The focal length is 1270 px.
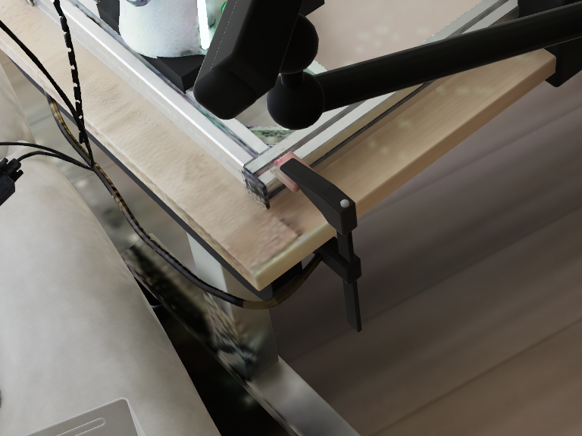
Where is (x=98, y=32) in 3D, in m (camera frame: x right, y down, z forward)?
(-0.226, -0.217, 1.479)

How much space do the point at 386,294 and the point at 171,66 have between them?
87.5cm

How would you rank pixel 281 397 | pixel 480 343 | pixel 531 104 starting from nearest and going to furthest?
pixel 281 397
pixel 480 343
pixel 531 104

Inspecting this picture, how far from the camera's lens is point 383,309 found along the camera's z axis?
214.9cm

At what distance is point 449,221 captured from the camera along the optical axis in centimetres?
225.0

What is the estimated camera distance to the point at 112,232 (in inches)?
91.08

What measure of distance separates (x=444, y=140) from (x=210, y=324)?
0.763 meters

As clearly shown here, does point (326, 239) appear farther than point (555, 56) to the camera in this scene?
No

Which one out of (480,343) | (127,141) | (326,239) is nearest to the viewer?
(326,239)

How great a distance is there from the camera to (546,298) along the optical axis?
2129mm

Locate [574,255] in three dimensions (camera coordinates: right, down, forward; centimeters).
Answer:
(48.3, 6.4, 217.8)

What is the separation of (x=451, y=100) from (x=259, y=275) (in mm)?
307

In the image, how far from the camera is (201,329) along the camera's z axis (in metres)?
2.025

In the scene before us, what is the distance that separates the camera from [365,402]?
204.1 cm

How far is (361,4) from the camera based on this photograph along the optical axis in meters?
1.518

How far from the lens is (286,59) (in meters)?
0.748

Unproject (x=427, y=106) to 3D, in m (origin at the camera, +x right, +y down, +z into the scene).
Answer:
(0.151, -0.123, 1.405)

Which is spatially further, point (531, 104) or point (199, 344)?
point (531, 104)

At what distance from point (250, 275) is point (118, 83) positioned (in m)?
0.326

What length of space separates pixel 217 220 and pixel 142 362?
1.172 feet

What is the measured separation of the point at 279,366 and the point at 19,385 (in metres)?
0.488

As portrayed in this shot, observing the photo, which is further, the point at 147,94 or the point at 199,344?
the point at 199,344

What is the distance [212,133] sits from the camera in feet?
4.466
